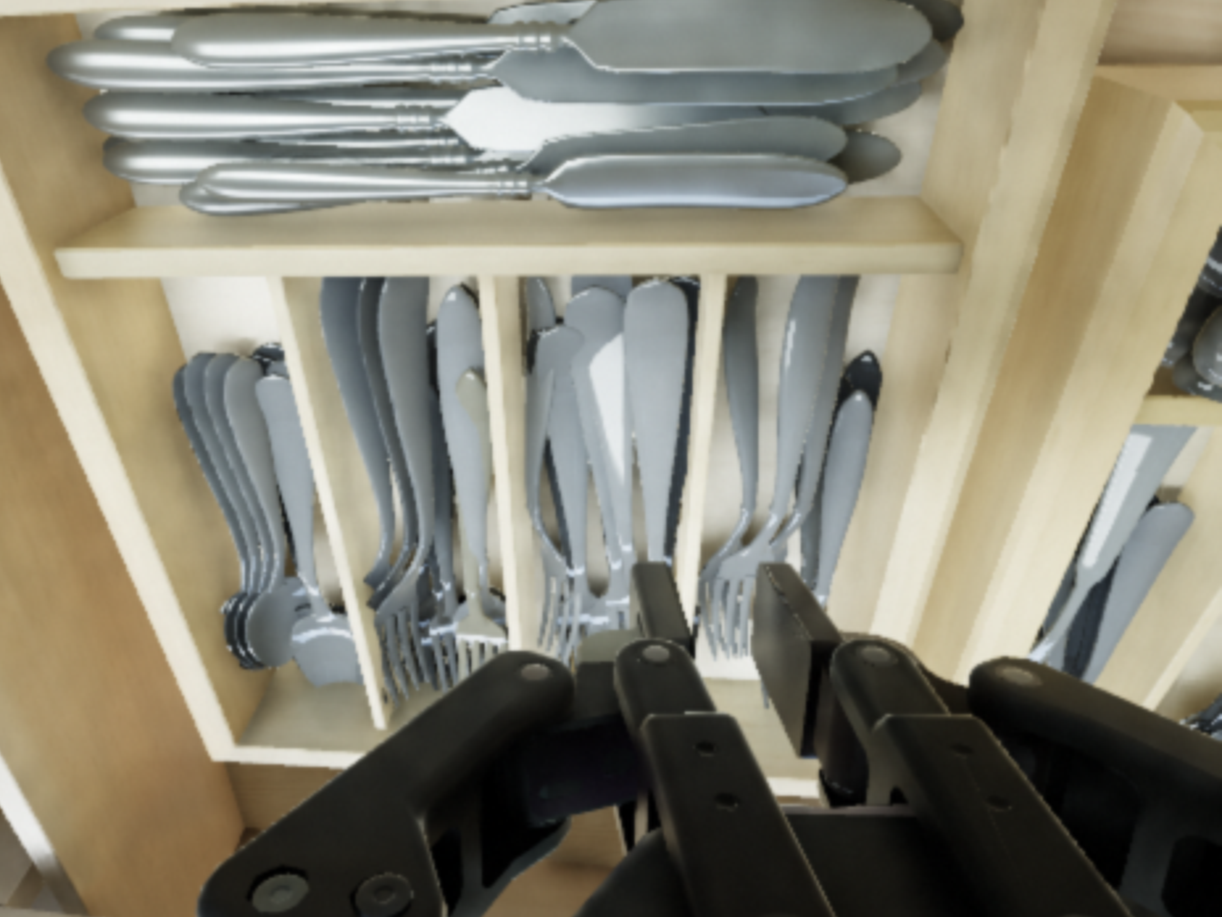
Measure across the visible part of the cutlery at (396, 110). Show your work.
Real size ≈ 24.5 cm
Edge pixels: (87, 119), (918, 95)
Size in pixels = √((918 − 87)² + (119 − 95)²) = 831 px
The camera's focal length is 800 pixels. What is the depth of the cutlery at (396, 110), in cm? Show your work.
Distance = focal length × real size ÷ size in pixels = 800 × 24.5 ÷ 831 = 23.6 cm
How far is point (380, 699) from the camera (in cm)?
35.9
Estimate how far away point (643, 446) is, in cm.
29.5
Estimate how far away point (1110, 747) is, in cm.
10.2
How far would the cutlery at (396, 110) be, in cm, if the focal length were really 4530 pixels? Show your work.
Distance = focal length × real size ÷ size in pixels = 4530 × 24.5 ÷ 831 = 133.6 cm
